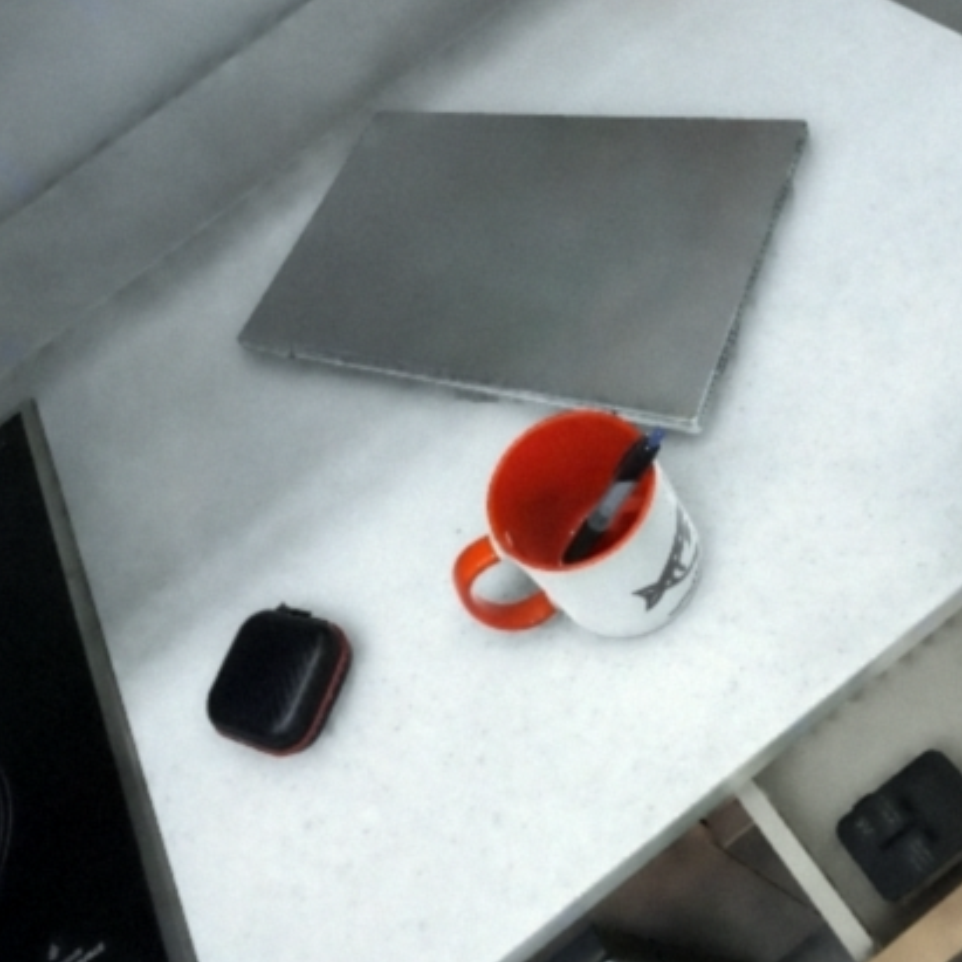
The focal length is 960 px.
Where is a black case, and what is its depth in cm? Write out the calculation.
Location: (260, 693)
Opposite edges: (250, 746), (311, 612)
Size in pixels = √((311 − 250)² + (746 − 612)²) = 147 px
Real size ≈ 7.7 cm
Depth = focal length × real size ÷ size in pixels = 960 × 7.7 ÷ 147 = 50.3 cm
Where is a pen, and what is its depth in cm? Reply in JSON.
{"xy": [647, 455], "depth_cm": 41.7}
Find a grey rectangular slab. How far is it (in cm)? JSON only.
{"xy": [609, 207], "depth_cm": 63.2}
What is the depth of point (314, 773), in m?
0.518
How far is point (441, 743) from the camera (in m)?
0.502
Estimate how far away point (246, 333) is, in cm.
68.8
